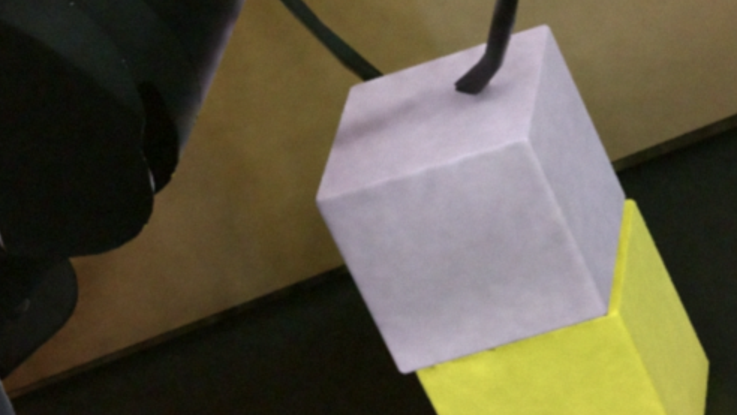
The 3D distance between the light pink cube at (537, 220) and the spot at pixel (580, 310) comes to 1.7 centimetres.
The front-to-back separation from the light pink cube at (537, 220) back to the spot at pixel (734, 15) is 9.8 centimetres.
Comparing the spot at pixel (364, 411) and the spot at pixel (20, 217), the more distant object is the spot at pixel (364, 411).
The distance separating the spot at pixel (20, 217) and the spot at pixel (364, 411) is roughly 19.3 centimetres.
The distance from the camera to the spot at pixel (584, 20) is 60.0 centimetres.
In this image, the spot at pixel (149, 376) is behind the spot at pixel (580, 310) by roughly 12.1 centimetres.
